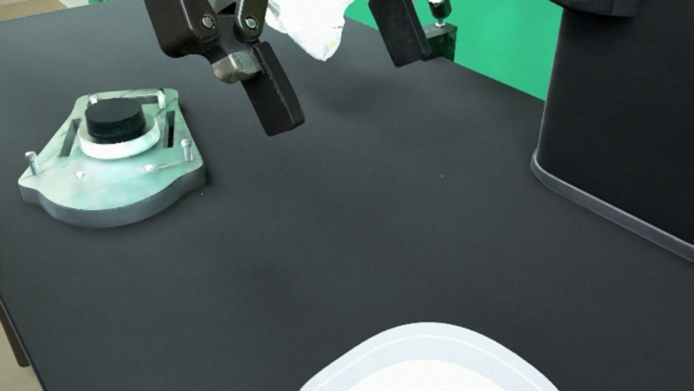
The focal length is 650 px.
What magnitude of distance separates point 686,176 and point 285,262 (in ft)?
1.211

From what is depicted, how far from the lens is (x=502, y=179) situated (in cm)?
72.6

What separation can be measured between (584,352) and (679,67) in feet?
0.833

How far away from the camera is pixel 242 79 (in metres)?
0.274

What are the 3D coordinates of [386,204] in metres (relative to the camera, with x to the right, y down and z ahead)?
(0.041, 0.009, 0.685)

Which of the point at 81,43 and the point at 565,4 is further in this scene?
the point at 81,43

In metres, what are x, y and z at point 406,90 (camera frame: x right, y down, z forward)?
(0.083, -0.147, 0.922)

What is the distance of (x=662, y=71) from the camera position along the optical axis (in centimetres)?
56.8

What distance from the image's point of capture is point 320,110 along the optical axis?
868 millimetres

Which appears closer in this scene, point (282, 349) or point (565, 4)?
point (282, 349)

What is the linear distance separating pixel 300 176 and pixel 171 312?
0.781 ft

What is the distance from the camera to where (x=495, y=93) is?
3.000 ft

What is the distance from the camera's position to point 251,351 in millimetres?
514

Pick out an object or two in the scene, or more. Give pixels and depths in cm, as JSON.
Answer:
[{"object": "black round disc", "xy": [114, 132], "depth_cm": 71.1}]

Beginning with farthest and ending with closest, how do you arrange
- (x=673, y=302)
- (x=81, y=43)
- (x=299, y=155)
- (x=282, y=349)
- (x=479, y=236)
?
(x=81, y=43) > (x=299, y=155) > (x=479, y=236) > (x=673, y=302) > (x=282, y=349)

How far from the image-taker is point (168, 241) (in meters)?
0.632

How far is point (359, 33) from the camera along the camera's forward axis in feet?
3.669

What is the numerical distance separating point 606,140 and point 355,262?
0.272 m
